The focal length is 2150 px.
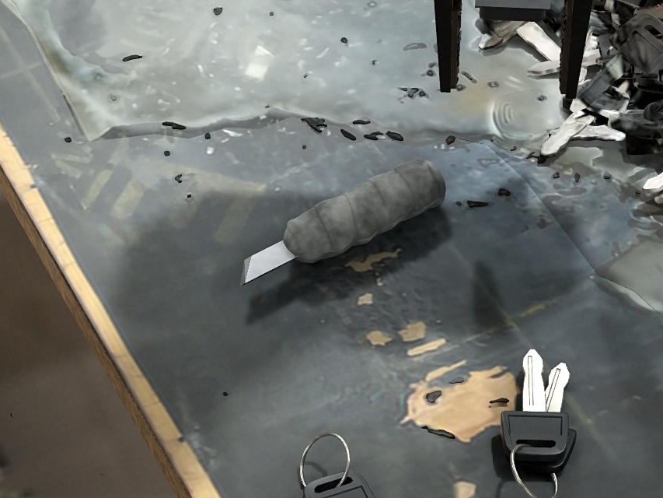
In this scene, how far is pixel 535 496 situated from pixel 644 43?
22.2 centimetres

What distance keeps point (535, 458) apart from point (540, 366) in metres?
0.045

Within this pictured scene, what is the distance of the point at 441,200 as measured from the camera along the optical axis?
0.901m

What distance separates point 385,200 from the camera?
34.97 inches

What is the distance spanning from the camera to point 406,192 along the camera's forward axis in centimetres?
89.1

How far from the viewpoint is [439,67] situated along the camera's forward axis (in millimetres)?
862

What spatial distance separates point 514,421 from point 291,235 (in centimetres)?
12.6

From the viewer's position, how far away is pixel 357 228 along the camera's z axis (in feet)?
2.894

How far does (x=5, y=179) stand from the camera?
0.935 metres

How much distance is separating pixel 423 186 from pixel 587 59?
114mm

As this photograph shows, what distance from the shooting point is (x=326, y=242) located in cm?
87.9

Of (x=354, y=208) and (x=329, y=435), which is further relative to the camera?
(x=354, y=208)

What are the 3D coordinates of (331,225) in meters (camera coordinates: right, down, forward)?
(0.000, -0.010, 0.879)

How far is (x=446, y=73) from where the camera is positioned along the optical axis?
864 millimetres

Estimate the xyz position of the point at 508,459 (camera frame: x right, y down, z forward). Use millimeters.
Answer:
(67, 80, 817)

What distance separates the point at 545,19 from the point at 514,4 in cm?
21.2

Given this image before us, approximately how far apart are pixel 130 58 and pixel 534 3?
259mm

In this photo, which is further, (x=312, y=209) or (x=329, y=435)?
(x=312, y=209)

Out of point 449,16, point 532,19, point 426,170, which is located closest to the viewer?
point 532,19

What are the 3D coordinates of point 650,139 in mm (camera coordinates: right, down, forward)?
(137, -47, 921)

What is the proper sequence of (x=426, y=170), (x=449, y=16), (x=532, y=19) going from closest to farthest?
1. (x=532, y=19)
2. (x=449, y=16)
3. (x=426, y=170)

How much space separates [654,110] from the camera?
0.919 meters

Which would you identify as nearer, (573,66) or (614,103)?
(573,66)
